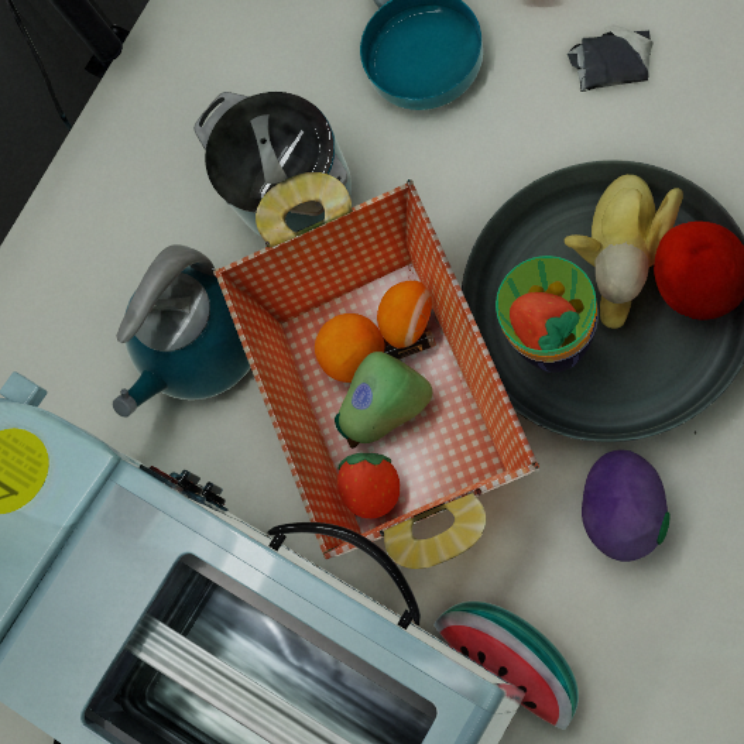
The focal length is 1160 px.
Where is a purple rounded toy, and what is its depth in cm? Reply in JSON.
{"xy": [638, 510], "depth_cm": 90.6}
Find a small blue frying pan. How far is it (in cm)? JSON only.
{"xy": [403, 55], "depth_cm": 109.4}
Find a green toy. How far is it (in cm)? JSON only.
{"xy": [367, 408], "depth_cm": 95.7}
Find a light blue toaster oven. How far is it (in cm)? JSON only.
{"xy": [21, 564], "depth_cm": 80.1}
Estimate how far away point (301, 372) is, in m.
1.026
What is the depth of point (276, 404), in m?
0.935
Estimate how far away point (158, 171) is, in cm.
110.0
